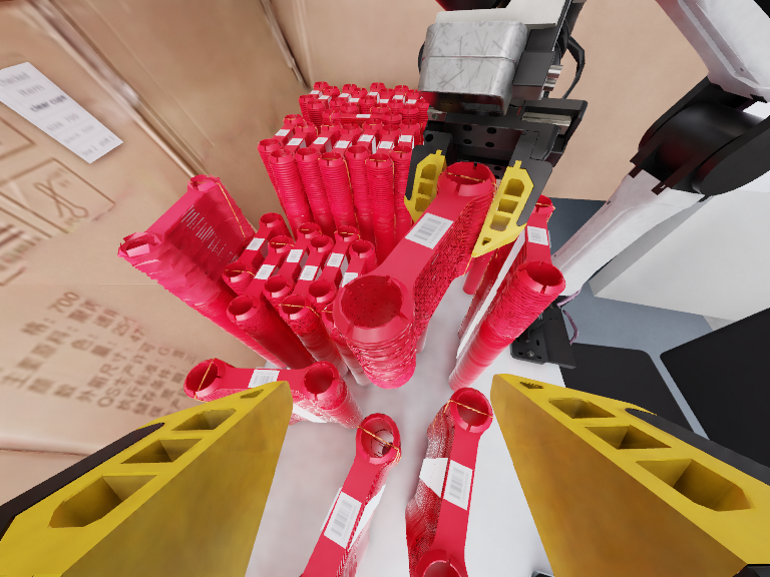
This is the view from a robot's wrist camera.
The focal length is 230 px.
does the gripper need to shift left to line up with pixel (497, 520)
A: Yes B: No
B: No
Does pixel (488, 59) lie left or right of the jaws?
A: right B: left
A: right
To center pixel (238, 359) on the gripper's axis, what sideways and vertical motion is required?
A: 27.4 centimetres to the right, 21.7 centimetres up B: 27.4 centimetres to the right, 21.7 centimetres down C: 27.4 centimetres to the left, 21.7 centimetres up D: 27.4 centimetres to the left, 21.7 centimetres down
D: 27.4 centimetres to the left, 21.7 centimetres down
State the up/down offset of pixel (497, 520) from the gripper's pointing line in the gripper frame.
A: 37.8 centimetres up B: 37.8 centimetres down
B: 37.8 centimetres down
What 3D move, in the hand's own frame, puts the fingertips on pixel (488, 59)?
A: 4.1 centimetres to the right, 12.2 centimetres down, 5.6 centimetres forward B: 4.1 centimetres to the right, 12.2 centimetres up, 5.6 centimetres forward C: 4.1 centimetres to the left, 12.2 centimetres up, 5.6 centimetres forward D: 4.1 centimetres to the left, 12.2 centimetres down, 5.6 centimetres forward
B: 4.1 centimetres to the right, 12.2 centimetres up, 5.6 centimetres forward
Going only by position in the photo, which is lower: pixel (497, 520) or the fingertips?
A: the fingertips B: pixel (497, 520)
B: pixel (497, 520)
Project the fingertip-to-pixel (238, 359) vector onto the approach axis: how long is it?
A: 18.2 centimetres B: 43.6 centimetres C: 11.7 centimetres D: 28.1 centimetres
D: 28.1 centimetres
